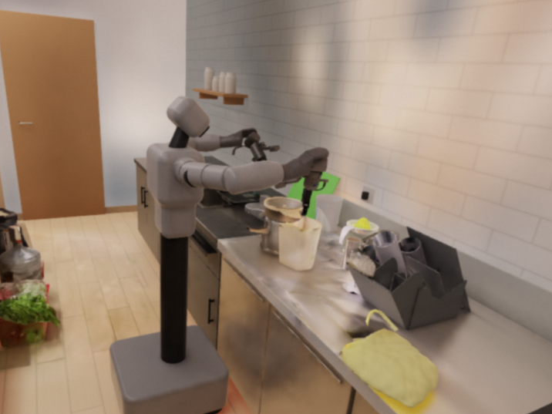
How far away from the viewer does the cupboard located at <203, 293> sit? Use a full sentence.
Answer:
In camera coordinates, the cupboard located at <203, 293> has a depth of 8.0 feet.
Need the closer of the yellow cloth located at <415, 377> and the dark grey organiser box located at <421, 296> to the camera. Use a full sentence.
Answer:
From the camera's viewpoint, the closer of the yellow cloth located at <415, 377> and the dark grey organiser box located at <421, 296> is the yellow cloth.
Distance between the dark grey organiser box located at <421, 296> and the translucent container located at <327, 209> please
Use a full sentence.
Answer:
A string stretched from the dark grey organiser box located at <421, 296> to the translucent container located at <327, 209> would measure 3.1 feet.
Depth comparison between the cream container located at <301, 234> and the spot at pixel <200, 287>: which is farther? Use a full sentence.
Answer:
In terms of distance to the camera, between the cream container located at <301, 234> and the spot at pixel <200, 287> the larger belongs to the spot at pixel <200, 287>.
Is the spot at pixel <193, 210> or the green leafy vegetables located at <20, 297> the nearer one? Use a full sentence.
Answer:
In this photo, of the spot at pixel <193, 210> and the green leafy vegetables located at <20, 297>, the one closer to the camera is the spot at pixel <193, 210>.
the depth at the translucent container located at <327, 209>? Use a full sentence.
Answer:
The translucent container located at <327, 209> lies at roughly 7.6 feet from the camera.
